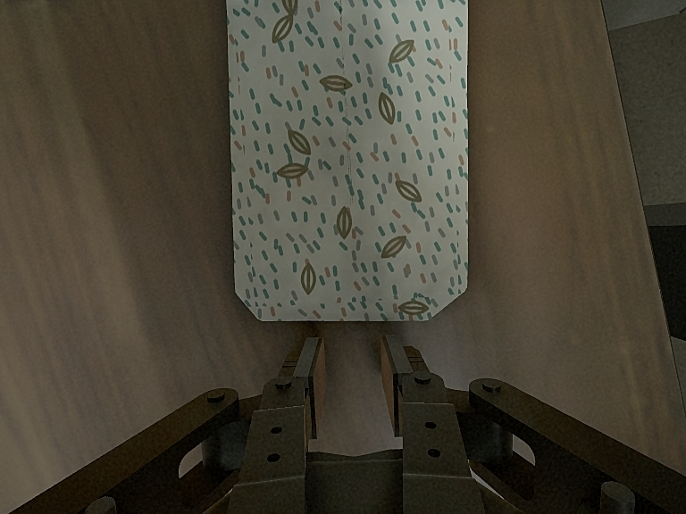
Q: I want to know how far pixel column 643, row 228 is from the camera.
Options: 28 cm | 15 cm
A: 15 cm
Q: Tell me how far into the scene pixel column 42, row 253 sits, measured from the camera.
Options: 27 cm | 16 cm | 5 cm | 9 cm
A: 16 cm
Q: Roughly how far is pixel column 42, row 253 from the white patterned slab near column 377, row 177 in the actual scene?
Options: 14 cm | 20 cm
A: 14 cm
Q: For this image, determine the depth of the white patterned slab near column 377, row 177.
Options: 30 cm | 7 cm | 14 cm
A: 14 cm
